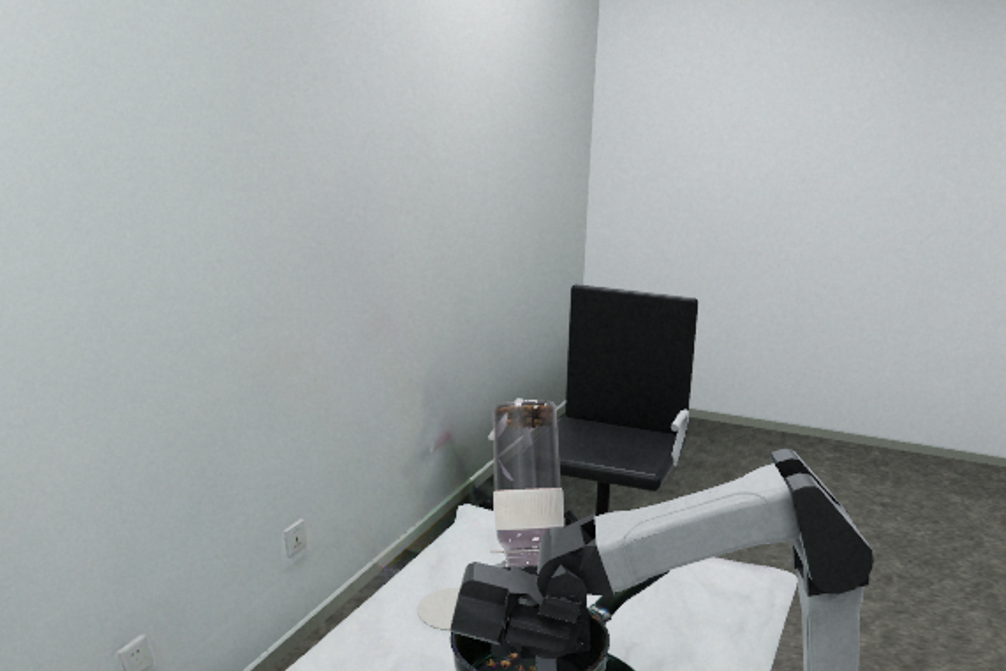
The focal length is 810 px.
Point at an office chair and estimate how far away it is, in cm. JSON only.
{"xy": [640, 423], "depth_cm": 279.9}
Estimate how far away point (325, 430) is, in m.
2.301
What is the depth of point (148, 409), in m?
1.603
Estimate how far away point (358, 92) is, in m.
2.141
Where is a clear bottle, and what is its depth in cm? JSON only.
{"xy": [515, 513], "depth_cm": 91.4}
